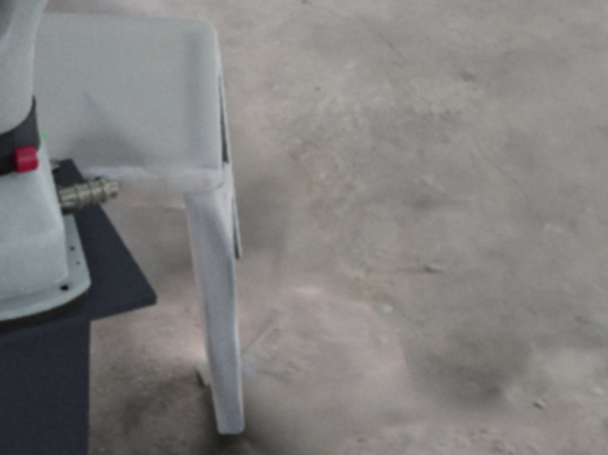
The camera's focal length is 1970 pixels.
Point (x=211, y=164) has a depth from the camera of 2.3m.
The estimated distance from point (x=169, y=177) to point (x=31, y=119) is 0.4m.
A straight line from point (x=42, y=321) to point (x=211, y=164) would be 0.5m long.
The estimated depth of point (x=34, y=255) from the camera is 1.8m.
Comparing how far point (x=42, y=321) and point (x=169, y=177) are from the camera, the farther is point (x=169, y=177).
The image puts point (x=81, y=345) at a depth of 2.0m.
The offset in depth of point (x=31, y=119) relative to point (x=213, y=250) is -0.5m.
